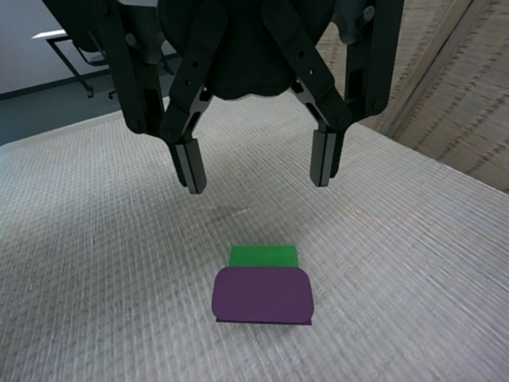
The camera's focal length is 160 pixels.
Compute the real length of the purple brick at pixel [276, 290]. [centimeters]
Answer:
6.0
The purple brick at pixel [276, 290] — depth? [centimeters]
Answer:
9.6
